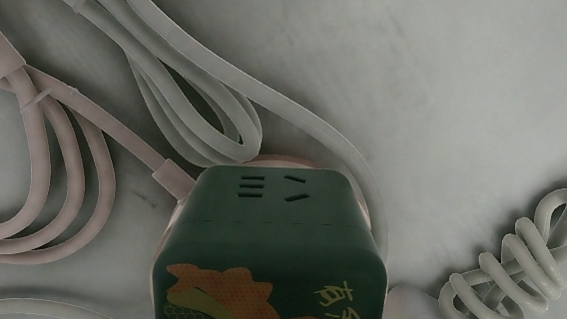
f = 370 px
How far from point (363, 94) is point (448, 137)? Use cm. I'd say 4.5 centimetres.
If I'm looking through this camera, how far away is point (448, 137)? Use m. Approximately 0.169 metres.
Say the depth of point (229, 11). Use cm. 14.8 centimetres, roughly.
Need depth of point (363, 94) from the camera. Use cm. About 16.1 centimetres from the camera.
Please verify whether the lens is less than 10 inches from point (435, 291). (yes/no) yes
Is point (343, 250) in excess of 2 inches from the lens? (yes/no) yes
